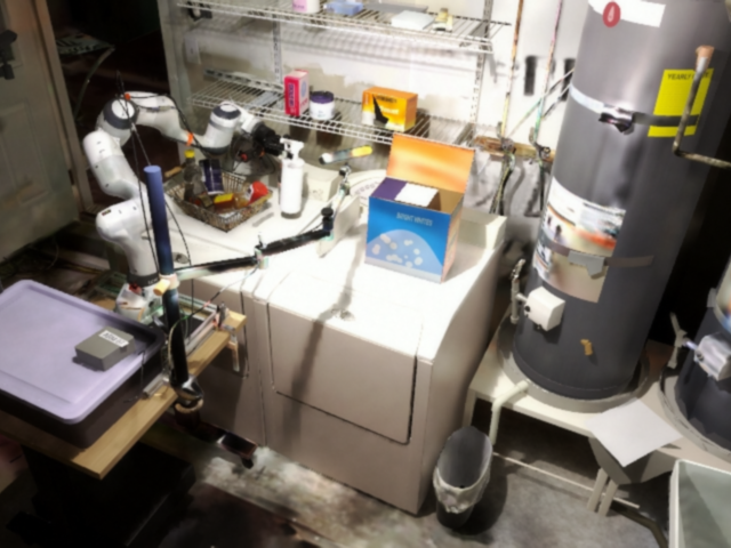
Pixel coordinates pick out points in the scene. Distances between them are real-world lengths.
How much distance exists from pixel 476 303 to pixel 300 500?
1038 mm

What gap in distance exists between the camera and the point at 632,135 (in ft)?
6.335

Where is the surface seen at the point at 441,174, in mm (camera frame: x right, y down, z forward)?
(251, -331, 2229)

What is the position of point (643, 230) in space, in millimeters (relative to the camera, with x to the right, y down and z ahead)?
(862, -136, 2090)

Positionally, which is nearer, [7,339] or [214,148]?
[7,339]

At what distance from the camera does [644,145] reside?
193.4 cm

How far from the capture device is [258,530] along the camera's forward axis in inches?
99.02

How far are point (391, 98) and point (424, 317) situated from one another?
32.65 inches

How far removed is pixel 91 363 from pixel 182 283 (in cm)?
63.8

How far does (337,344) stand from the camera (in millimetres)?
2244

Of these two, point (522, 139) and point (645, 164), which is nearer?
point (645, 164)

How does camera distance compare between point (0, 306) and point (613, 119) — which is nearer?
point (613, 119)

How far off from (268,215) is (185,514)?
3.894 ft

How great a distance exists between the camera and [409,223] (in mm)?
2182

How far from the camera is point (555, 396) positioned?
2.475 metres

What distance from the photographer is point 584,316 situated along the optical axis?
2321mm

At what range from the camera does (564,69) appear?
242.2cm
